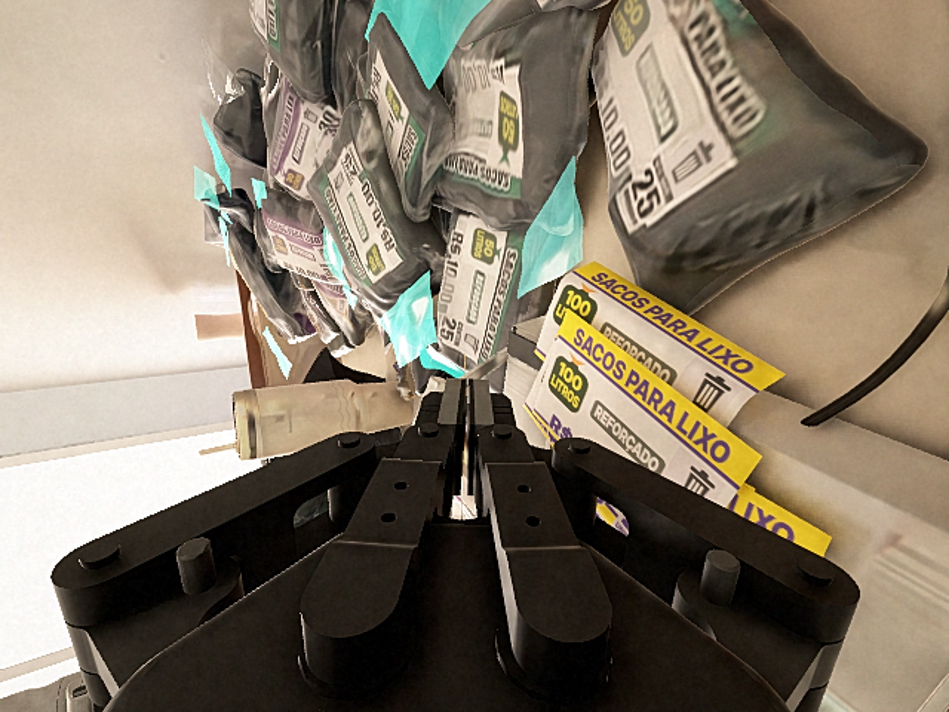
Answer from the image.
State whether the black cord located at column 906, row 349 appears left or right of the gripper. Easy: right.
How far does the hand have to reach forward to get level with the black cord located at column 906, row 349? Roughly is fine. Still 6 cm.
